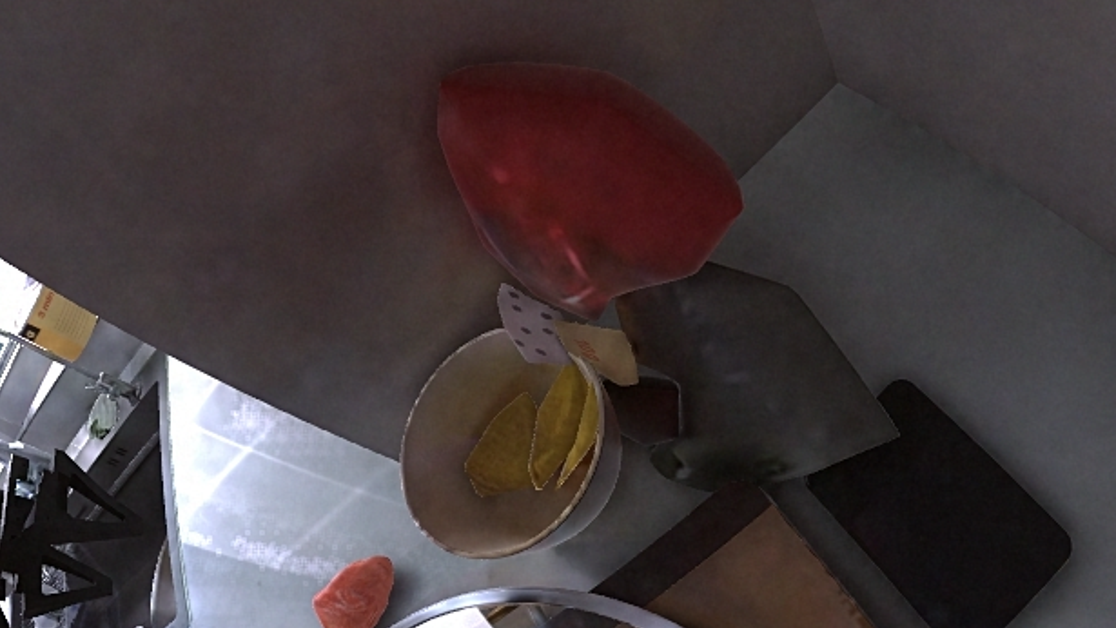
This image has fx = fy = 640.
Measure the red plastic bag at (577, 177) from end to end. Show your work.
Actual span ~ 12.6 cm
Edges: (461, 68), (683, 277)
Span in the image = sqrt((683 - 461)**2 + (277 - 68)**2) = 305 px
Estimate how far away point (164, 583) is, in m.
0.808
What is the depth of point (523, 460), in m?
0.351
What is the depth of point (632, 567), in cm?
29.8
